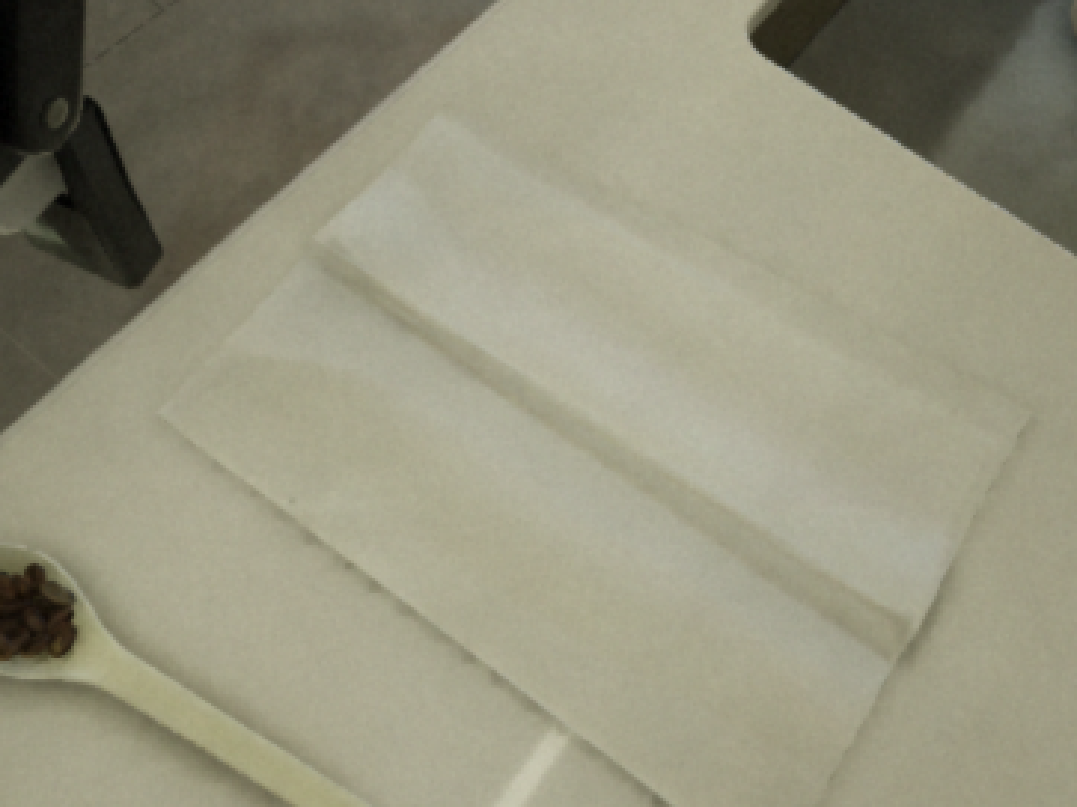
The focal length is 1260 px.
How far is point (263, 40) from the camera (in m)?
1.647
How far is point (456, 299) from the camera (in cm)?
45.0
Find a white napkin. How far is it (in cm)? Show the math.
Position in the image: (412, 394)
Endpoints: (333, 220), (904, 648)
Size in pixels = √((904 - 333)² + (648 - 220)²) = 714 px
True size ≈ 23.8 cm
Depth = focal length · true size / size in pixels = 1260 · 23.8 / 714 = 42.0 cm
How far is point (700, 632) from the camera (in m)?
0.399
